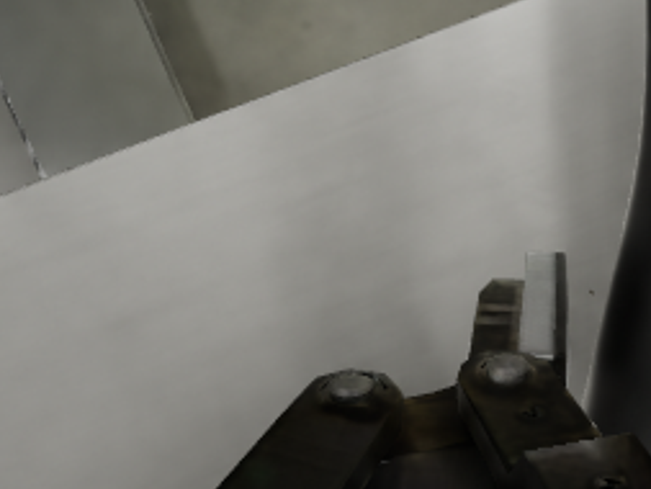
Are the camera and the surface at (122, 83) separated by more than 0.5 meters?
Yes.
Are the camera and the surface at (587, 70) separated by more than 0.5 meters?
No.
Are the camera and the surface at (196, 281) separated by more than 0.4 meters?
No.
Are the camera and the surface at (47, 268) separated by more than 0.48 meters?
No.
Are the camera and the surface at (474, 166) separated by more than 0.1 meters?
Yes.
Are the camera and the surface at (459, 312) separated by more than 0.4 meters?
No.
